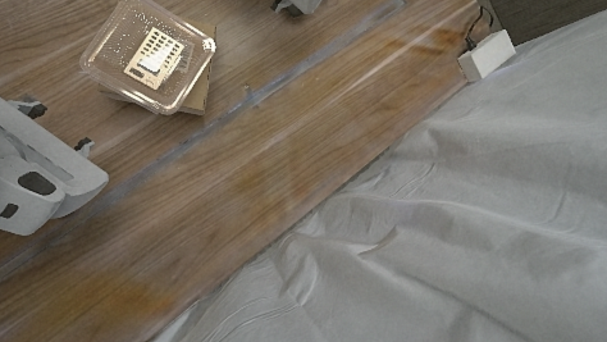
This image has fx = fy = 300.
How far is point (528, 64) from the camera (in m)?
0.649
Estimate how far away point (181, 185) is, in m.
0.575
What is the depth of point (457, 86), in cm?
78.2
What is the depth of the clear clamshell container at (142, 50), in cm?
45.0
